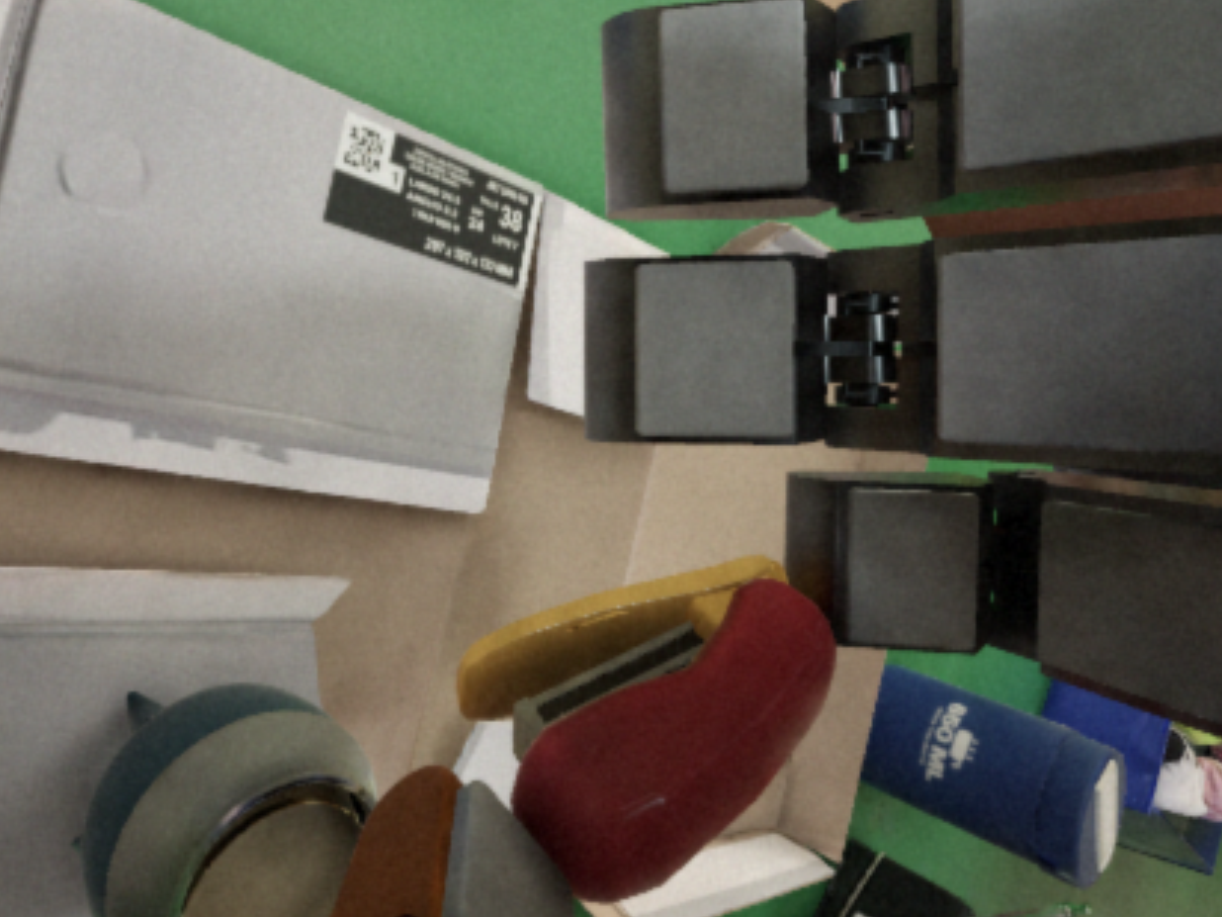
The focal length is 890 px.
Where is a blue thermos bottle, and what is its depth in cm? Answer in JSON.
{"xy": [950, 767], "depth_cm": 54.6}
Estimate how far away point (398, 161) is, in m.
0.323
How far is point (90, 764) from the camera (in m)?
0.276
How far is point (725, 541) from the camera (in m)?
0.490
